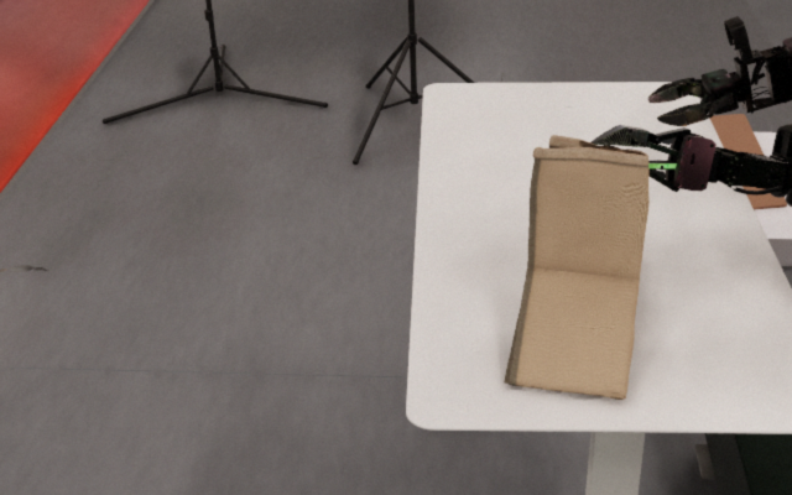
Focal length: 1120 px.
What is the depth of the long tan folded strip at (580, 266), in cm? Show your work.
Actual span ≈ 35.9 cm
Edges: (565, 392), (596, 145)
Span in the image = √((596 - 565)² + (392 - 145)²) = 249 px
Distance = focal length × actual span / span in the image = 1120 × 35.9 / 249 = 161.5 cm
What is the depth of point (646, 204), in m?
1.61
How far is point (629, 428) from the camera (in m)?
1.48
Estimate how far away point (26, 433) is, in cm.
274.9
